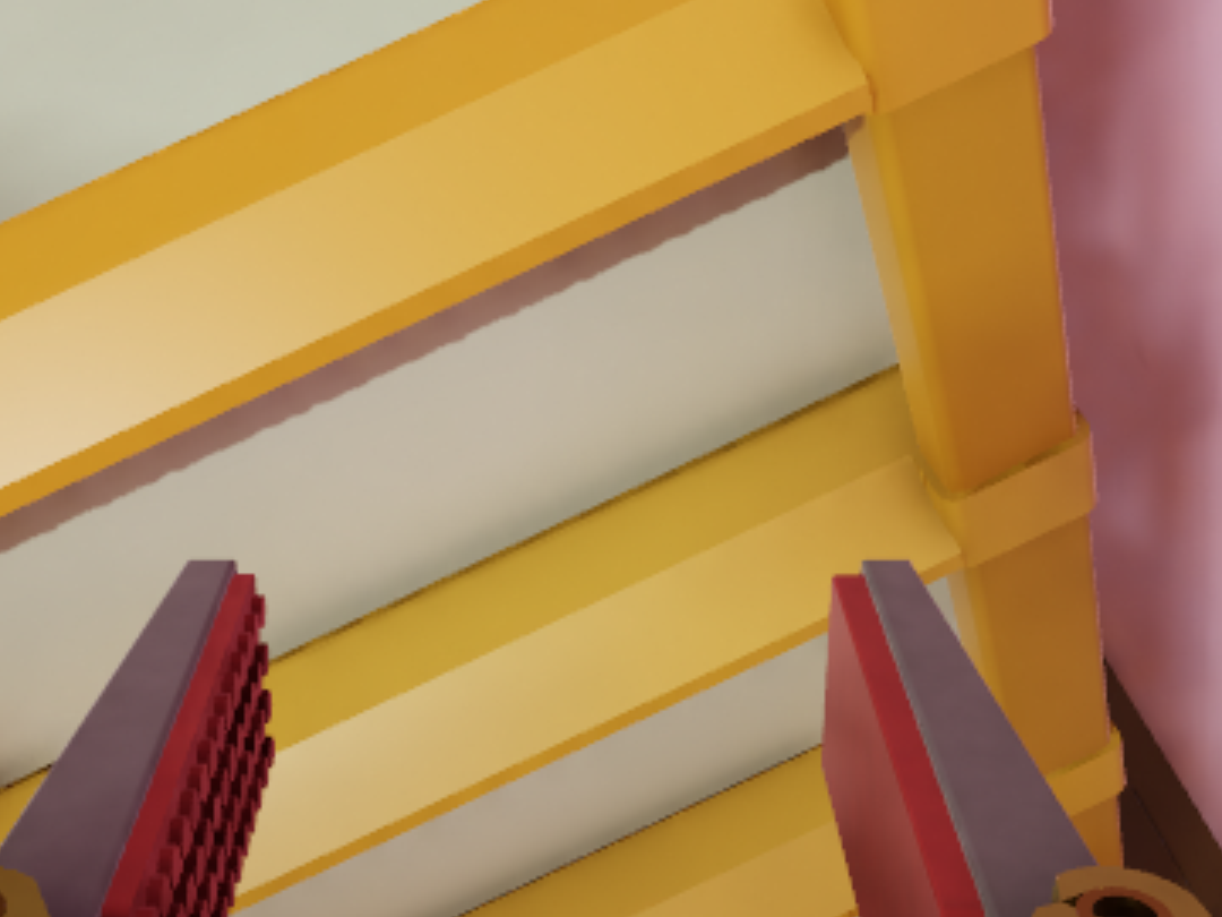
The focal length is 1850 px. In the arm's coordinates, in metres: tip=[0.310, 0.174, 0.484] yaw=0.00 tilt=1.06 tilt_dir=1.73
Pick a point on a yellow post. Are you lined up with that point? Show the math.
Yellow post: pixel (958, 307)
Spot straight below the gripper: below the picture
Error right in the picture ≈ 0.046 m
Error up in the picture ≈ 0.152 m
Picture right, in the arm's axes = (cos(yaw), sin(yaw)) = (cos(0.00), sin(0.00)) = (1.000, 0.000)
Picture up, in the arm's axes = (-sin(yaw), cos(yaw)) = (0.000, 1.000)
Move = error right * picture right + error up * picture up = 0.046 * (1.000, 0.000) + 0.152 * (0.000, 1.000) = (0.046, 0.152) m
Target = tip + move = (0.310, 0.174) + (0.046, 0.152) = (0.356, 0.326) m
Distance to move = sqrt(0.046^2 + 0.152^2) = 0.159 m
Lined up (within 0.02 m)? 0.159 >= 0.02, so no
